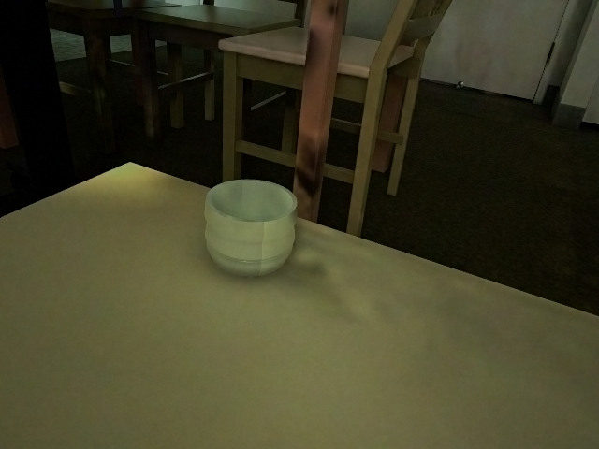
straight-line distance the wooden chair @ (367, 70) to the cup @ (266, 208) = 28.3 inches.
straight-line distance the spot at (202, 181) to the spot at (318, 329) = 47.9 inches.
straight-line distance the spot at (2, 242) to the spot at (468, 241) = 46.1 inches.
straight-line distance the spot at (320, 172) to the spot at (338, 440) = 33.1 inches.
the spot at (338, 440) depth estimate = 8.4 inches.
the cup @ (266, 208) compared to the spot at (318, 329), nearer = The spot at (318, 329).
